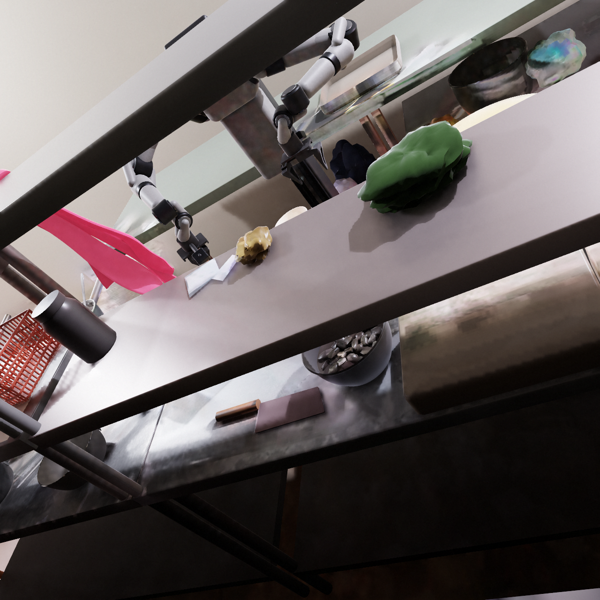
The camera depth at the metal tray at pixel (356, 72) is 2.31 m.
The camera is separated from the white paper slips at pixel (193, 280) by 1.13 m.
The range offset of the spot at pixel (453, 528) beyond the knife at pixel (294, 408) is 0.27 m.
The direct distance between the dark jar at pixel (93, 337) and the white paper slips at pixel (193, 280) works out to 0.25 m.
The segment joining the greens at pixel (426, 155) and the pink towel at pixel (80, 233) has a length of 0.81 m.
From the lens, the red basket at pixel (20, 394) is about 1.18 m away.
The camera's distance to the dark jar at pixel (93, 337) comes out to 1.12 m.
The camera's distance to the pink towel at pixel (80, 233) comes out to 1.21 m.
